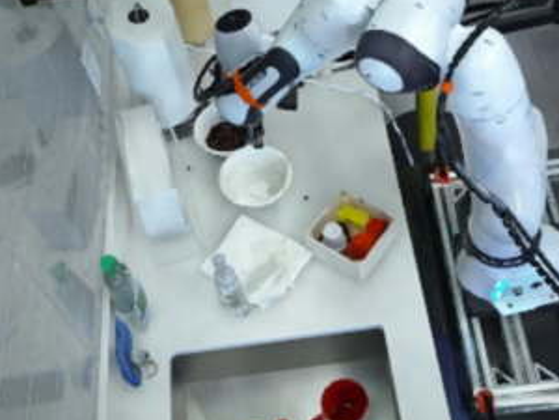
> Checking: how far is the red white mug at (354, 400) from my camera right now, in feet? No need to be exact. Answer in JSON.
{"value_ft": 5}
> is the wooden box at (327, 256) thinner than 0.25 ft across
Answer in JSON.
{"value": false}
